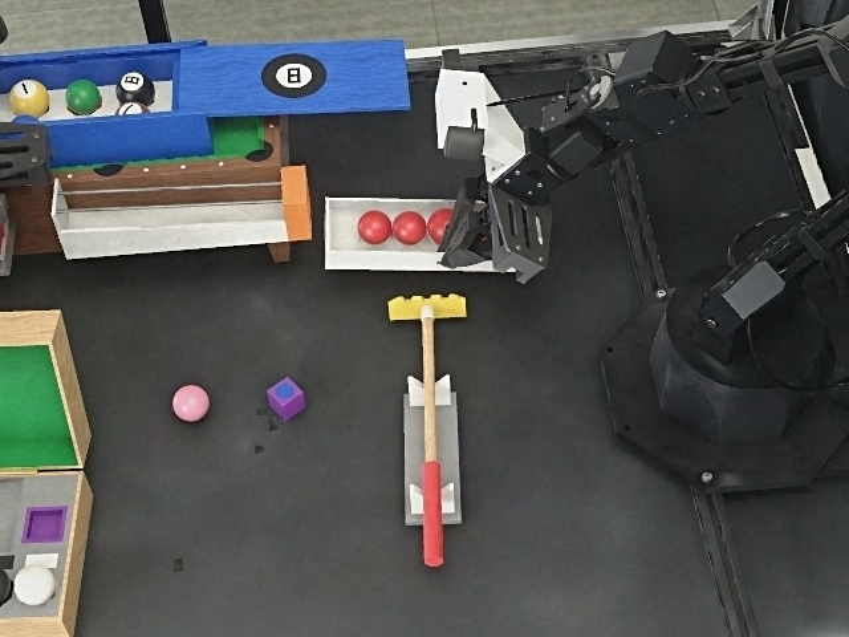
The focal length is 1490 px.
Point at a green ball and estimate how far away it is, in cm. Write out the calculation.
Pixel: (77, 96)
Opposite edges: (70, 84), (95, 109)
Size in the image = √((95 - 70)² + (109 - 84)²) = 35 px
True size ≈ 3.0 cm
Distance = focal length · true size / size in the image = 1490 · 3.0 / 35 = 127.7 cm
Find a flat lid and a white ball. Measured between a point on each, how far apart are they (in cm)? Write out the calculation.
Flat lid: at (203, 86), depth ≈ 126.5 cm
White ball: at (33, 579), depth ≈ 110.0 cm
Difference across the image ≈ 40.0 cm
Depth difference = 126.5 - 110.0 = 16.5 cm
Total distance = √(difference across the image² + depth difference²) = √(40.0² + 16.5²) = 43.3 cm
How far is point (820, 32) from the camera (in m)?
0.894
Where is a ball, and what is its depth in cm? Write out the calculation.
Pixel: (23, 97)
Opposite edges: (9, 98), (49, 98)
Size in the image = 49 - 9 = 40 px
True size ≈ 3.3 cm
Distance = focal length · true size / size in the image = 1490 · 3.3 / 40 = 122.9 cm
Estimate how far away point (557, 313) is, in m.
1.312
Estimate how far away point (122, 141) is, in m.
1.257
